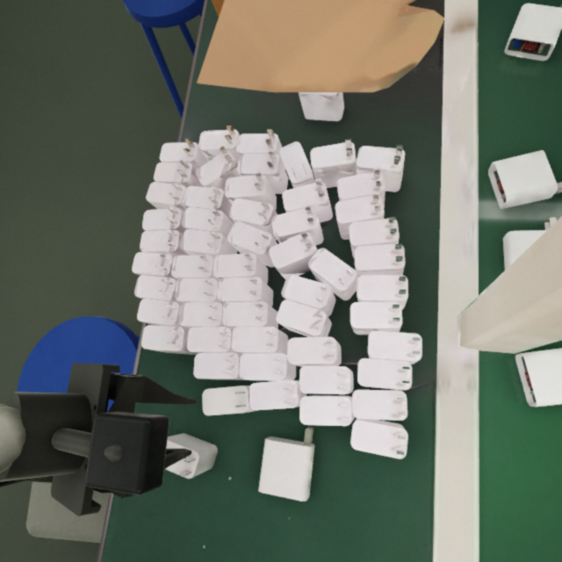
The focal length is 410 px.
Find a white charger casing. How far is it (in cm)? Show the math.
Location: (231, 394)
Edges: (202, 402), (249, 398)
Apparent size = √((249 − 202)² + (402 − 398)²) = 47 px
Real size ≈ 5.0 cm
Depth = focal length × real size / apparent size = 410 × 5.0 / 47 = 43.6 cm
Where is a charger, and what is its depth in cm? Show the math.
Location: (533, 184)
Edges: (519, 155), (530, 202)
Apparent size = √((530 − 519)² + (202 − 155)²) = 48 px
Real size ≈ 5.3 cm
Depth = focal length × real size / apparent size = 410 × 5.3 / 48 = 45.3 cm
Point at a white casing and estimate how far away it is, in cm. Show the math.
Location: (262, 392)
Edges: (276, 381), (278, 409)
Apparent size = √((278 − 276)² + (409 − 381)²) = 28 px
Real size ≈ 2.7 cm
Depth = focal length × real size / apparent size = 410 × 2.7 / 28 = 39.5 cm
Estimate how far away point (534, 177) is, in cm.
43.3
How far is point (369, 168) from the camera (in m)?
0.447
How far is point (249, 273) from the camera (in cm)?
44.7
